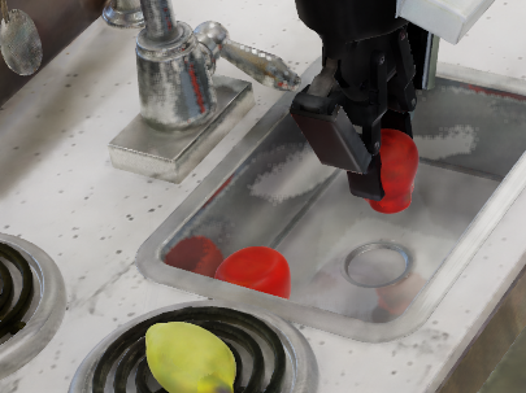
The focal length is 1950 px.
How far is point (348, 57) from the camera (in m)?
1.094
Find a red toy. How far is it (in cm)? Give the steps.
Pixel: (398, 166)
Endpoints: (384, 213), (404, 133)
Apparent span = sqrt((404 - 384)^2 + (213 - 133)^2) = 82 px
Real span ≈ 5.0 cm
Depth = focal length * real span / apparent span = 1950 * 5.0 / 82 = 118.9 cm
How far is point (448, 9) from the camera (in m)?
1.003
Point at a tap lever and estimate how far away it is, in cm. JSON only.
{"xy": [274, 69], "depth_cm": 121.4}
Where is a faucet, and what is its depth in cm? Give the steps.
Pixel: (161, 31)
Endpoints: (142, 12), (172, 5)
Apparent span = sqrt((172 - 142)^2 + (12 - 5)^2) = 31 px
Real span ≈ 1.8 cm
Depth = focal length * real span / apparent span = 1950 * 1.8 / 31 = 113.2 cm
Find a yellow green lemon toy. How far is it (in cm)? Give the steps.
Pixel: (192, 371)
Endpoints: (146, 357), (233, 357)
Apparent span = 233 - 146 = 87 px
Real span ≈ 4.5 cm
Depth = focal length * real span / apparent span = 1950 * 4.5 / 87 = 100.9 cm
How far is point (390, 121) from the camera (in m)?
1.182
